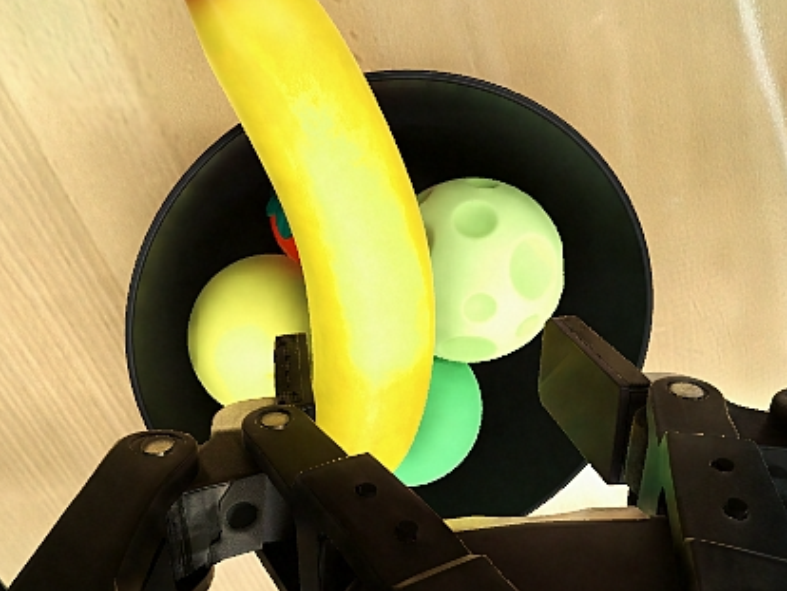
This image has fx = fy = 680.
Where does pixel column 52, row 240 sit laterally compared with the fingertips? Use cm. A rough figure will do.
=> About 12 cm to the left.
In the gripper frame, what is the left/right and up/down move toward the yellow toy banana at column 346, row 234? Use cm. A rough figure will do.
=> 2 cm to the left and 3 cm up should do it.
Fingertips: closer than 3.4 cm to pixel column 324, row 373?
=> Nope.
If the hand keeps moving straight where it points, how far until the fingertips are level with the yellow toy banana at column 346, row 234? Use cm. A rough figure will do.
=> Approx. 2 cm.
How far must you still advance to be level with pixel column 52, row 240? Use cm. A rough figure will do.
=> Approx. 12 cm.
